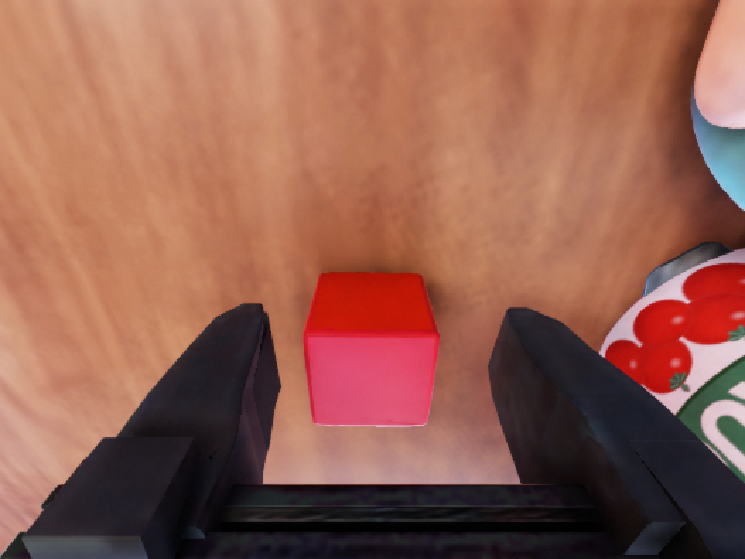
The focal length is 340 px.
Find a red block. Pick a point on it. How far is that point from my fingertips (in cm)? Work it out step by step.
Where the fingertips would meet: pixel (385, 352), depth ≈ 8.6 cm
Red block: pixel (385, 364), depth ≈ 7.5 cm
Forward = object depth - fingertip depth = 7.5 - 8.6 = -1.1 cm
Right of the fingertips ≈ -0.1 cm
Down from the fingertips ≈ 0.1 cm
Distance = √(forward² + right² + down²) = √((-1.1)² + (-0.1)² + 0.1²) = 1.1 cm
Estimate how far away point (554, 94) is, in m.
0.074
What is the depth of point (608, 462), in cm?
4.6
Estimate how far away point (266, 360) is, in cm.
7.1
